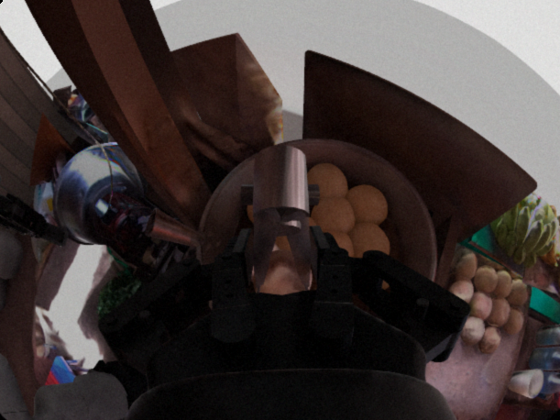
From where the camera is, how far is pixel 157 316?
82 millimetres

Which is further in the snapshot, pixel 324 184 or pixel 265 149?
pixel 324 184

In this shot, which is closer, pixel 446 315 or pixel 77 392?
pixel 446 315

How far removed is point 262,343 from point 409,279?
6.3 cm

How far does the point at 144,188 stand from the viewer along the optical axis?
3.083ft

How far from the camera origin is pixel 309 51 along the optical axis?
378mm

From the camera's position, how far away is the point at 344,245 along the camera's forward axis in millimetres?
374

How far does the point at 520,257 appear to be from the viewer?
0.343 metres

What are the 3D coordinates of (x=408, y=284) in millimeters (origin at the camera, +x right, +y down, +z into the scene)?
(50, 29, 83)

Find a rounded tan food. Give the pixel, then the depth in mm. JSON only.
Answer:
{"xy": [465, 257], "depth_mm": 458}

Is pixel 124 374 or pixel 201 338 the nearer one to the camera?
pixel 201 338

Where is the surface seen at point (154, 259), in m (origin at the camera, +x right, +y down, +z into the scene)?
(-0.633, 0.247, 1.112)

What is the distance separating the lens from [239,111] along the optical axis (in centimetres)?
38.5

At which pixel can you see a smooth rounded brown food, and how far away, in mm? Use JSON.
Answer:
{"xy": [334, 207], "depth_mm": 398}

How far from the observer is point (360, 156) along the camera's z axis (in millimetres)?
427

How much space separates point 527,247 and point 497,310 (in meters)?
0.172

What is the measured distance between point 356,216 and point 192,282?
0.343m

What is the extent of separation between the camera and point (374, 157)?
41.0 cm

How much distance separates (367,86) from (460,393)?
69.5cm
